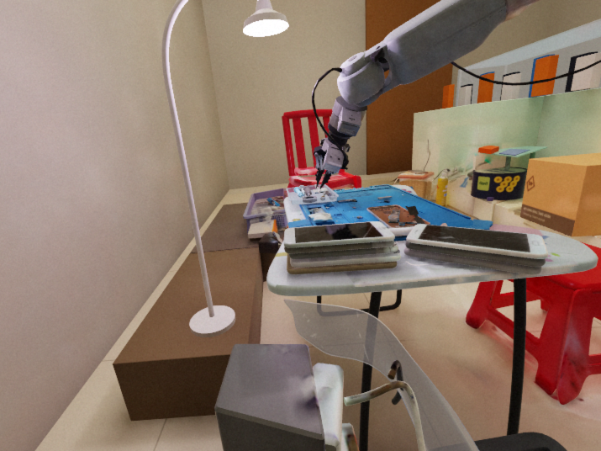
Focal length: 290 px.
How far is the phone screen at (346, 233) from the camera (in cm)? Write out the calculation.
Actual span ≈ 15.6 cm
Endpoints: (284, 238), (390, 230)
Span in pixels = √((390 - 284)² + (238 - 230)²) = 106 px
Distance = focal length · actual span / span in pixels = 290 · 15.6 / 106 = 42.7 cm
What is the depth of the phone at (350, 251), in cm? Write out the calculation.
Actual span ≈ 15.1 cm
Endpoints: (291, 258), (398, 247)
Span in pixels = √((398 - 291)² + (258 - 247)²) = 108 px
Distance = focal length · actual span / span in pixels = 290 · 15.1 / 108 = 40.5 cm
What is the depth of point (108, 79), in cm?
111.2
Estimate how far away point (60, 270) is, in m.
0.790
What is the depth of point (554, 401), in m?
0.636
